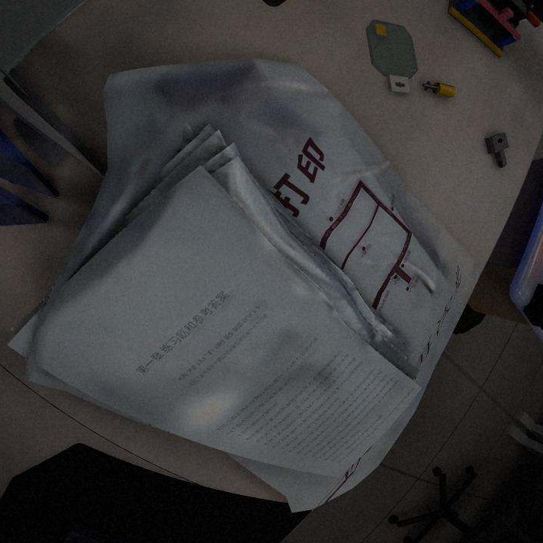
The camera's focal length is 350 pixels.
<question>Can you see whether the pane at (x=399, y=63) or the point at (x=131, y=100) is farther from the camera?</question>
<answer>The pane at (x=399, y=63)</answer>
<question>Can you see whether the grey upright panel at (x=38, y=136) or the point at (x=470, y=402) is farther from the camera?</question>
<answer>The point at (x=470, y=402)</answer>
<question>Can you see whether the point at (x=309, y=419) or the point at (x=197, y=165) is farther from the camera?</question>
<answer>The point at (x=309, y=419)</answer>
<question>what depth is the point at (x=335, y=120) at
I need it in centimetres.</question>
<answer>32.1 cm</answer>
